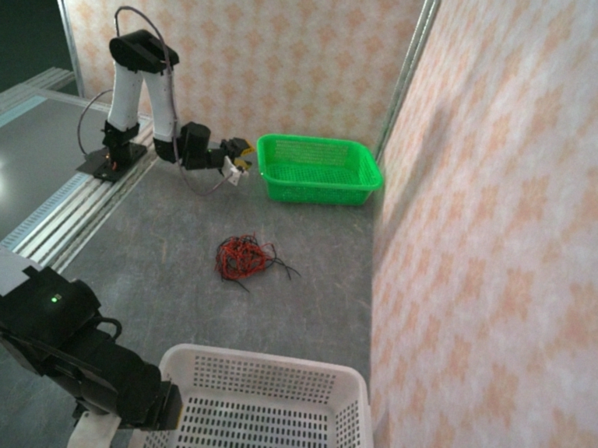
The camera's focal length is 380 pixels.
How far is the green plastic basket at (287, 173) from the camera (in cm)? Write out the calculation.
Actual span ≈ 37.9 cm
Edges: (258, 166), (381, 173)
Span in pixels = √((381 - 258)² + (173 - 166)²) = 123 px
Distance from the camera = focal length × actual span / span in pixels = 380 × 37.9 / 123 = 117.1 cm
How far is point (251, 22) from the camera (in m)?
1.139
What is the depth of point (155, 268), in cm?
89.1
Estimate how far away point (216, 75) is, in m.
1.263
